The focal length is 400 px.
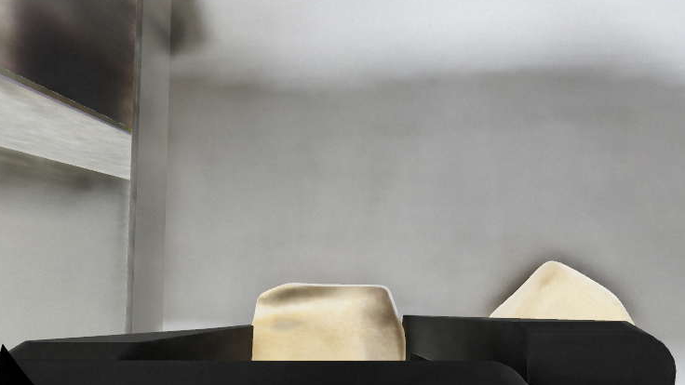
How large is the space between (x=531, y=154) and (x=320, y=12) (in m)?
0.112

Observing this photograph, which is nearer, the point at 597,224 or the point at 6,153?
the point at 597,224

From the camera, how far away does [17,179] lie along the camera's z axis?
303 millimetres

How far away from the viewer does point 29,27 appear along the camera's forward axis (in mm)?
116

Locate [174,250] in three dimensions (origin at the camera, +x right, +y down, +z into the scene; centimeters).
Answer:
(-7.4, 2.6, 17.6)

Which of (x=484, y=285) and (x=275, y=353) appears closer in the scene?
(x=275, y=353)

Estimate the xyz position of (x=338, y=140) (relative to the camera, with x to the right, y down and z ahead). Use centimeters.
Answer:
(-0.2, -2.3, 17.7)

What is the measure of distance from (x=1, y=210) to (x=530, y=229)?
0.345 metres

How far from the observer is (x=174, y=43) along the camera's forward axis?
189 millimetres

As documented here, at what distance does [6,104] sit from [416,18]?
16.0cm

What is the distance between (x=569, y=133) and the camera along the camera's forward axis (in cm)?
16.9

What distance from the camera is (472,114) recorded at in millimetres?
173

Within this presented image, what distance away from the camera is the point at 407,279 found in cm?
16.7

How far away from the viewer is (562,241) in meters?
0.164

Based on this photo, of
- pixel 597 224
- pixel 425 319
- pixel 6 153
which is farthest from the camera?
pixel 6 153

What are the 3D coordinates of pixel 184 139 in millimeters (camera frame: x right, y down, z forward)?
(-72, -24, 182)

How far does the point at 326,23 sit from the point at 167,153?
93mm

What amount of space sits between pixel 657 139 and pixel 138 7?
0.220m

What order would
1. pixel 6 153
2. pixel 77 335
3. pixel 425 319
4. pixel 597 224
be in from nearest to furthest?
pixel 425 319 < pixel 597 224 < pixel 6 153 < pixel 77 335

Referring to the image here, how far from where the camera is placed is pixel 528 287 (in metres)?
0.152

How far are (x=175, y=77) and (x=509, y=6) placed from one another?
0.502 feet

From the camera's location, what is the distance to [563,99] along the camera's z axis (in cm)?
17.1
